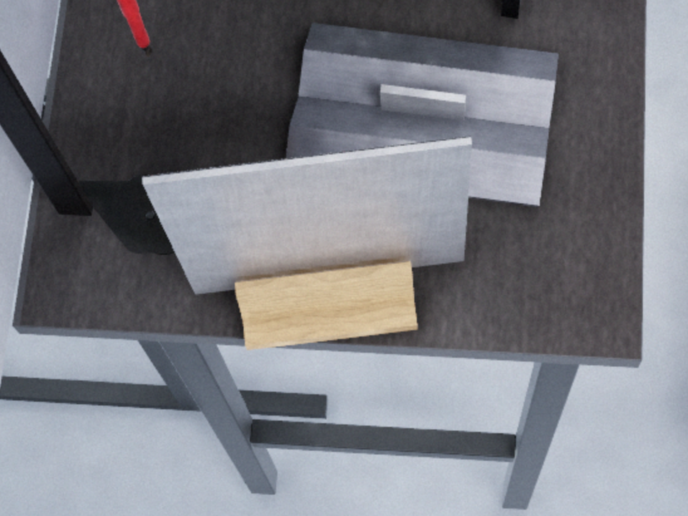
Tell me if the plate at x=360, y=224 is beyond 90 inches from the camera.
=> No.
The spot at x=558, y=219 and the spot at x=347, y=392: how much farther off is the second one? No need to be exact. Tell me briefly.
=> About 33 inches further away.
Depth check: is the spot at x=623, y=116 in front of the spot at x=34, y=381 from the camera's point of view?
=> Yes.
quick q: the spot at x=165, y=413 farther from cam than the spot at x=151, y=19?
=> Yes.
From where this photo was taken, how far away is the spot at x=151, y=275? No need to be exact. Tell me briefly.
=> Roughly 39 inches from the viewpoint.
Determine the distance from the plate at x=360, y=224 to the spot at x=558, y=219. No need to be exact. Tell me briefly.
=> About 7 inches.
